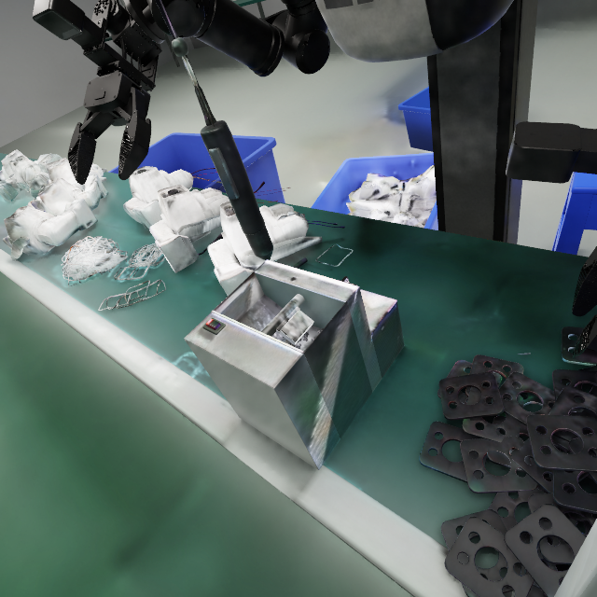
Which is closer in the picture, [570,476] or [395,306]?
[570,476]

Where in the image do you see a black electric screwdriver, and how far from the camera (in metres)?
(215, 141), 0.511 metres

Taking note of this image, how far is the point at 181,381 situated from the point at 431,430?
346 millimetres

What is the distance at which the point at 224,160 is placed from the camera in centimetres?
52.7

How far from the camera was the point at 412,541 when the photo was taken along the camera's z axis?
36.4cm

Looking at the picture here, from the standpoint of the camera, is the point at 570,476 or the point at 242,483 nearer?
the point at 570,476

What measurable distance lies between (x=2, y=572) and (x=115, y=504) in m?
0.134

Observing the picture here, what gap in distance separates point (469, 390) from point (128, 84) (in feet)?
2.033

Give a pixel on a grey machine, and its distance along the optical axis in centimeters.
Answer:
(296, 403), 36.7 centimeters

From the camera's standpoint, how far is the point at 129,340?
27.19 inches

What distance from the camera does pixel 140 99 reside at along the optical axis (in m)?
0.602

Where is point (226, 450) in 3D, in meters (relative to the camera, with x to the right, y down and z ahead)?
(-0.086, 0.181, 0.487)

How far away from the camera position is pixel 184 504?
1.485 ft

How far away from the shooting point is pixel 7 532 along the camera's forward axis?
490 millimetres

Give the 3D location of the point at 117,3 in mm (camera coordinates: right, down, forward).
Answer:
(-265, -431, 596)

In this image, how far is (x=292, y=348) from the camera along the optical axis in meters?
0.362

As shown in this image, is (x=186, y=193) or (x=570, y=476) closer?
(x=570, y=476)

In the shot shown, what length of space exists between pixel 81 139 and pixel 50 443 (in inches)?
17.90

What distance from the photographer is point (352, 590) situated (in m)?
0.353

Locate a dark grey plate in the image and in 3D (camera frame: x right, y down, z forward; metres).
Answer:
(480, 367), at (0.206, 0.077, 0.461)
